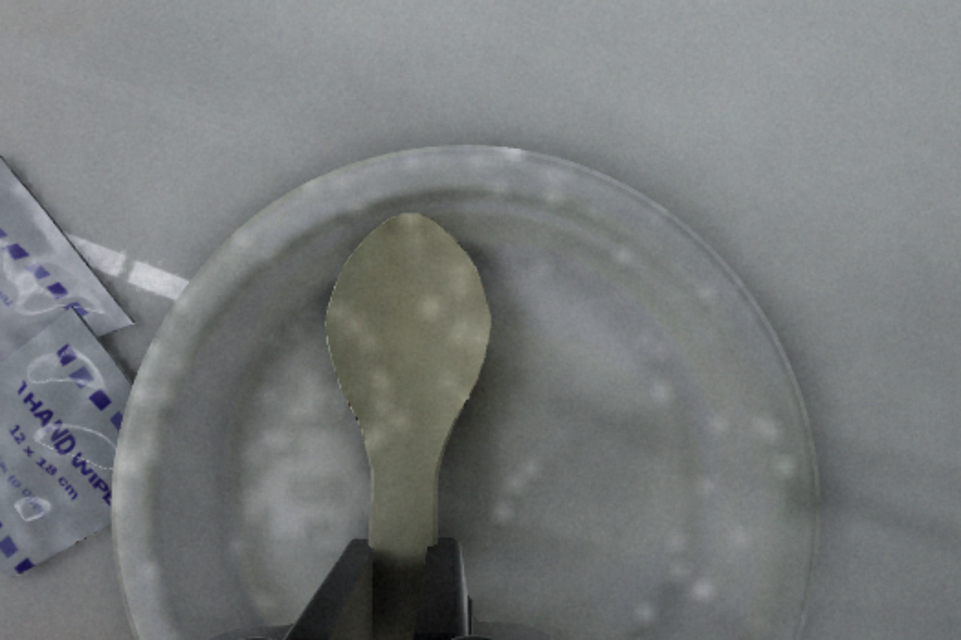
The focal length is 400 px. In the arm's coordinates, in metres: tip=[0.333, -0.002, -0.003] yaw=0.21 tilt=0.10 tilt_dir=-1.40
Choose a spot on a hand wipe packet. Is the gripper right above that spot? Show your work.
Hand wipe packet: at (6, 272)
Spot straight below the gripper: (413, 555)
Error right in the picture ~ -0.103 m
Error up in the picture ~ 0.069 m
Picture right, in the arm's axes = (cos(yaw), sin(yaw)) = (cos(0.21), sin(0.21)) = (0.978, 0.208)
Picture up, in the arm's axes = (-sin(yaw), cos(yaw)) = (-0.208, 0.978)
Move = error right * picture right + error up * picture up = -0.103 * (0.978, 0.208) + 0.069 * (-0.208, 0.978) = (-0.115, 0.046) m
Target = tip + move = (0.333, -0.002) + (-0.115, 0.046) = (0.218, 0.044) m
Distance to move = sqrt((-0.115)**2 + 0.046**2) = 0.124 m
Lined up (within 0.02 m)? 0.124 >= 0.02, so no
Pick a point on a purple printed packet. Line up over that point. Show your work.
Purple printed packet: at (35, 448)
Spot straight below the gripper: (413, 555)
Error right in the picture ~ -0.090 m
Error up in the picture ~ 0.026 m
Picture right, in the arm's axes = (cos(yaw), sin(yaw)) = (cos(0.21), sin(0.21)) = (0.978, 0.208)
Picture up, in the arm's axes = (-sin(yaw), cos(yaw)) = (-0.208, 0.978)
Move = error right * picture right + error up * picture up = -0.090 * (0.978, 0.208) + 0.026 * (-0.208, 0.978) = (-0.093, 0.007) m
Target = tip + move = (0.333, -0.002) + (-0.093, 0.007) = (0.240, 0.005) m
Distance to move = sqrt((-0.093)**2 + 0.007**2) = 0.093 m
Already lined up (within 0.02 m)? 0.093 >= 0.02, so no
